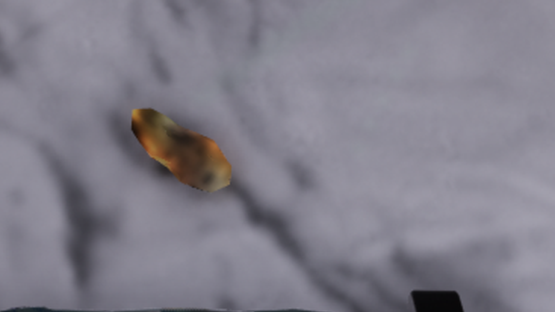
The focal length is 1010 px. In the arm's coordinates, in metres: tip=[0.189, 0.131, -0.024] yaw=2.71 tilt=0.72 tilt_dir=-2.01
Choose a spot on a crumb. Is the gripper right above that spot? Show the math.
Crumb: at (189, 153)
Going straight down, the gripper lands at: (183, 305)
Gap right in the image ~ 0.002 m
Gap up in the image ~ 0.027 m
Image right, in the arm's axes = (cos(yaw), sin(yaw)) = (cos(2.71), sin(2.71)) = (-0.908, 0.418)
Image up, in the arm's axes = (-sin(yaw), cos(yaw)) = (-0.418, -0.908)
Move = gap right * image right + gap up * image up = 0.002 * (-0.908, 0.418) + 0.027 * (-0.418, -0.908) = (-0.013, -0.024) m
Target = tip + move = (0.189, 0.131) + (-0.013, -0.024) = (0.176, 0.107) m
Distance to move = sqrt((-0.013)**2 + (-0.024)**2) = 0.027 m
Lined up (within 0.02 m)? 0.027 >= 0.02, so no
